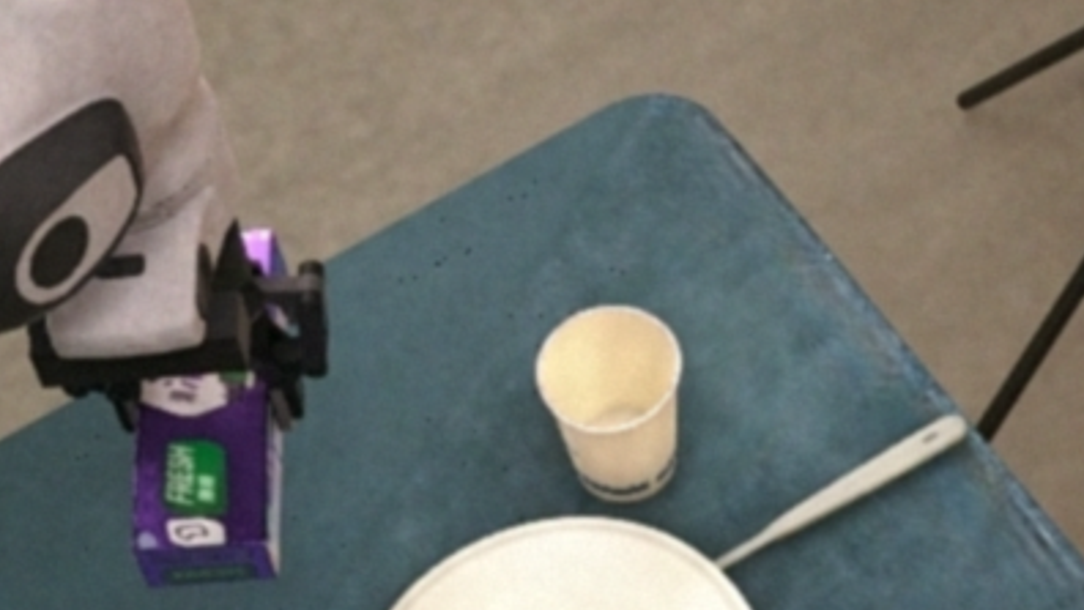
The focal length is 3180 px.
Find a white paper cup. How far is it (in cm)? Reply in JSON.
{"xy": [606, 378], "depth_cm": 165.2}
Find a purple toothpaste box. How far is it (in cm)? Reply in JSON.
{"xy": [228, 452], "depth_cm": 149.1}
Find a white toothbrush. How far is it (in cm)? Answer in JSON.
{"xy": [852, 482], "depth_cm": 163.1}
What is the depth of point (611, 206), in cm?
176.2
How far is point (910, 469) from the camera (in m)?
1.639
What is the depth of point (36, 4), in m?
1.238
